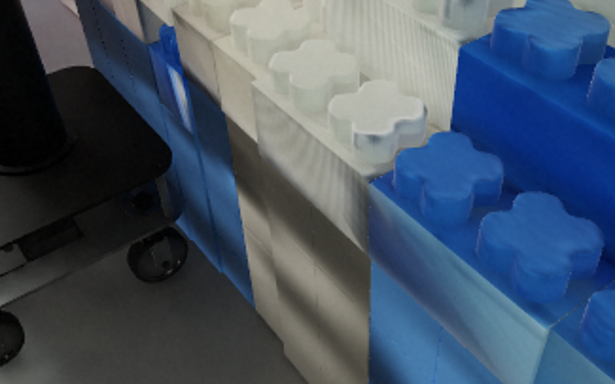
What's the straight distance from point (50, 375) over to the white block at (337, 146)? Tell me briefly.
distance from point (50, 375) to the white block at (337, 146) is roughly 102 cm

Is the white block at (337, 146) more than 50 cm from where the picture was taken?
yes

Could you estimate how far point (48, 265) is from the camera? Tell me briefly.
Seen from the camera, point (48, 265) lies at a depth of 154 cm.

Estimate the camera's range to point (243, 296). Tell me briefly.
The camera is separated from point (243, 296) by 178 cm.

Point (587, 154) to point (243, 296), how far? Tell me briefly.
In the real scene, point (587, 154) and point (243, 296) are separated by 114 cm, point to point.

